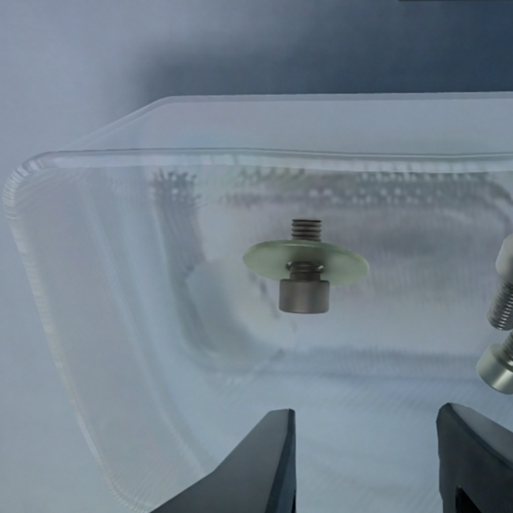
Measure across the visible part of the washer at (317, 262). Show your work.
Real span: about 3.1 cm
Edges: (243, 256), (368, 267)
Apparent span = sqrt((368 - 243)^2 + (267 - 256)^2) = 125 px
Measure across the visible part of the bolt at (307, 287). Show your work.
Real span: about 1.3 cm
Edges: (279, 287), (329, 287)
Apparent span = 329 - 279 = 50 px
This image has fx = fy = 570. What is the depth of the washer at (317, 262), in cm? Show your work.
Depth = focal length * real span / apparent span = 570 * 3.1 / 125 = 14.1 cm
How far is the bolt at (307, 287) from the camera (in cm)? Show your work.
Depth = focal length * real span / apparent span = 570 * 1.3 / 50 = 14.8 cm
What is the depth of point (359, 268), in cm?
14.1
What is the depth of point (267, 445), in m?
0.080
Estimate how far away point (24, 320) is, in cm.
18.5
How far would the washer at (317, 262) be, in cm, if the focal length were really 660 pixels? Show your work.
Depth = focal length * real span / apparent span = 660 * 3.1 / 125 = 16.4 cm
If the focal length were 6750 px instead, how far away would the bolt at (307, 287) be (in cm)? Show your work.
Depth = focal length * real span / apparent span = 6750 * 1.3 / 50 = 175.5 cm
